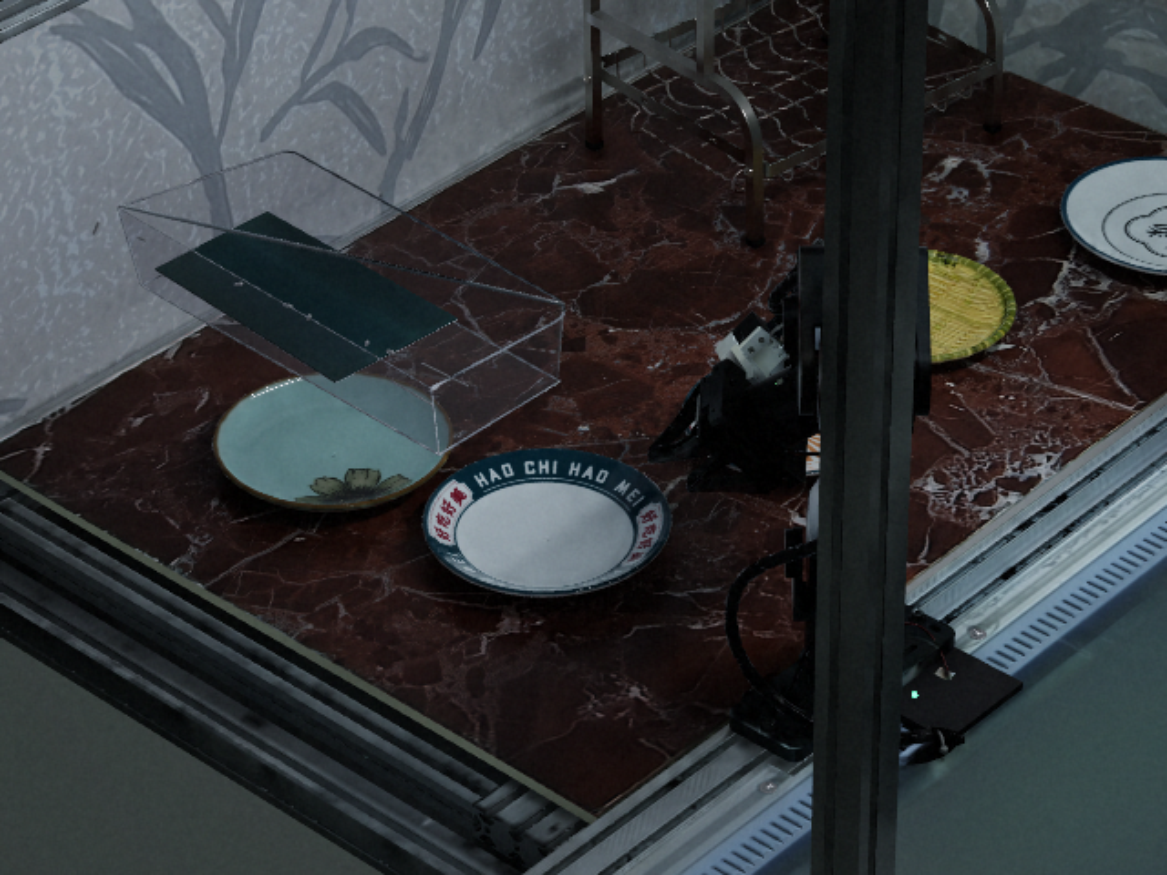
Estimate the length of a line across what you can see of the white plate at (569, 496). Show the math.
True size ≈ 20.1 cm
Opposite edges: (423, 523), (670, 523)
Size in pixels = 670 - 423 = 247 px
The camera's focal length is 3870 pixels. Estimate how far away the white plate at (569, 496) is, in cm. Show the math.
Depth = focal length * true size / size in pixels = 3870 * 20.1 / 247 = 314.9 cm
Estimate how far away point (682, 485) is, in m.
3.230
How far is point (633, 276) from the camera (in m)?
3.496
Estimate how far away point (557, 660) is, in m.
3.040
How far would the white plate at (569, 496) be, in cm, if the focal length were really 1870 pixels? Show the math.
Depth = focal length * true size / size in pixels = 1870 * 20.1 / 247 = 152.2 cm
